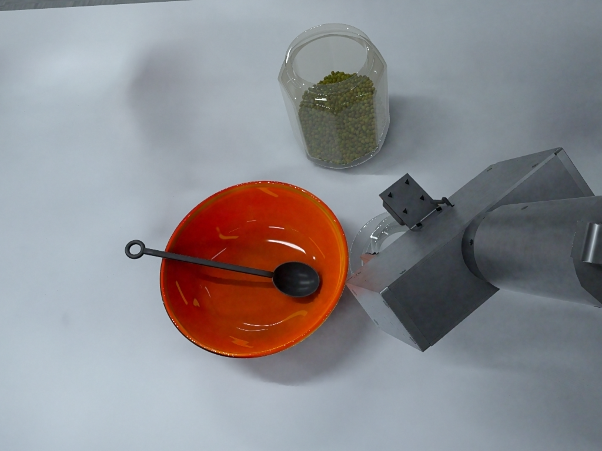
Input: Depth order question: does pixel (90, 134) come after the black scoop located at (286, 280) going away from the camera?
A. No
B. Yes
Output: B. Yes
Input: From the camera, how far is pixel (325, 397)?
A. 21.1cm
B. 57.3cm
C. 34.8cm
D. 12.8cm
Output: B. 57.3cm
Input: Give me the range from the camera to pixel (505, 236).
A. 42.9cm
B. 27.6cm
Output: B. 27.6cm
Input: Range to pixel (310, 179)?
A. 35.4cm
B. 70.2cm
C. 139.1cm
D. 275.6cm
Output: B. 70.2cm
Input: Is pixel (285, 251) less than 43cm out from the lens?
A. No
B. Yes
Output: A. No
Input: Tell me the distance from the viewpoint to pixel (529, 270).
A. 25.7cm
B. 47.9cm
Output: A. 25.7cm
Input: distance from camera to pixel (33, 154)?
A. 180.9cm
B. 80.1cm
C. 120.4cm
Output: B. 80.1cm
